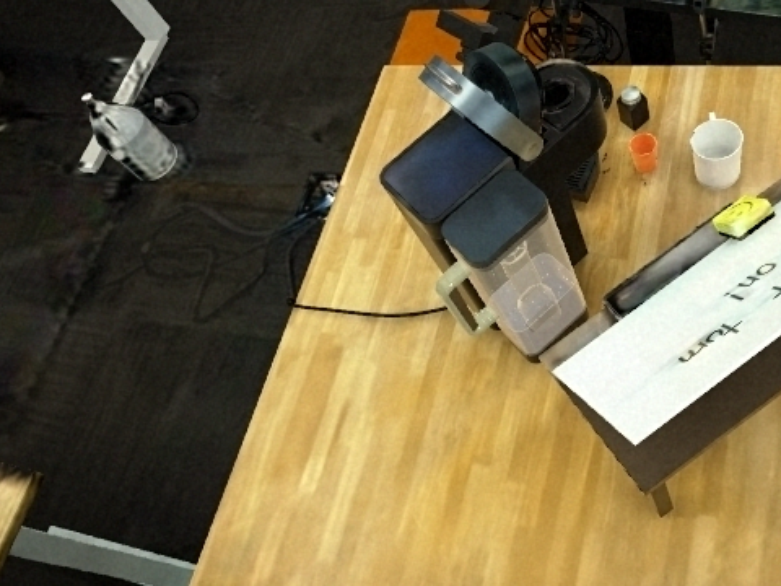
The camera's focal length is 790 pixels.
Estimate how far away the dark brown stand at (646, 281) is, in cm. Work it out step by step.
True size ≈ 16.0 cm
Opposite edges: (608, 310), (717, 229)
Apparent size = √((717 − 608)² + (310 − 229)²) = 136 px
Distance from the camera = focal length × true size ÷ apparent size = 790 × 16.0 ÷ 136 = 92.9 cm
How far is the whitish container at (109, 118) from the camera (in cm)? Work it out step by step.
True size ≈ 33.8 cm
Opposite edges: (85, 94), (164, 173)
Apparent size = √((164 − 85)² + (173 − 94)²) = 112 px
Distance from the camera = focal length × true size ÷ apparent size = 790 × 33.8 ÷ 112 = 238.4 cm
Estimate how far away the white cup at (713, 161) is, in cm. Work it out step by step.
True size ≈ 10.1 cm
Opposite edges: (711, 188), (718, 119)
Apparent size = √((718 − 711)² + (188 − 119)²) = 69 px
Distance from the camera = focal length × true size ÷ apparent size = 790 × 10.1 ÷ 69 = 115.6 cm
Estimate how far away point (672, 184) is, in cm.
120.9
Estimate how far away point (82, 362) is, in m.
2.345
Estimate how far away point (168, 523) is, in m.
2.023
